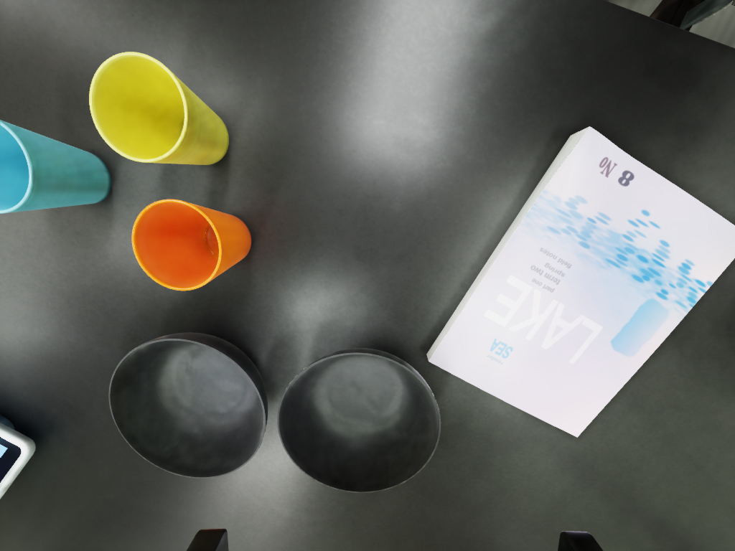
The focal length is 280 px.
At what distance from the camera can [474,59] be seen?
27.3 centimetres

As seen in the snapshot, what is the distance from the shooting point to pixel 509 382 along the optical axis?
0.32 m

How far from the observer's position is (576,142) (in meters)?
0.26

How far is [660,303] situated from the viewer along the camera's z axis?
29.7 cm

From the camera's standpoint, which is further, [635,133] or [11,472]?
[11,472]

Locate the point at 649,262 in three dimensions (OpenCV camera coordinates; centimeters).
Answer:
(28.8, -1.3, 28.7)

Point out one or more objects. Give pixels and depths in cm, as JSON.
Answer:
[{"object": "yellow cup", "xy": [128, 95], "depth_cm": 23.9}, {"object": "white book", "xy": [563, 364], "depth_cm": 31.5}, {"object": "orange cup", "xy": [192, 262], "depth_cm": 29.0}]

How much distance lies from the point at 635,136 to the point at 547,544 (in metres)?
0.53

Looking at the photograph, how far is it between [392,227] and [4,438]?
1.827 ft

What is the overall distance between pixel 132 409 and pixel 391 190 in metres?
0.39

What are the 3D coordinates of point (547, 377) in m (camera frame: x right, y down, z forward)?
(0.204, 0.116, 0.319)

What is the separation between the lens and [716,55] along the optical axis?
0.863ft

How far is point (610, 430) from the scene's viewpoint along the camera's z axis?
1.145 feet

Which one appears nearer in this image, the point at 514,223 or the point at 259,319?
the point at 514,223

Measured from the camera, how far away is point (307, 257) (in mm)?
321

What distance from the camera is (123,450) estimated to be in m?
0.39

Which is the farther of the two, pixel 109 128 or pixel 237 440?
pixel 237 440

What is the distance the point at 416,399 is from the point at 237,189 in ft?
1.04
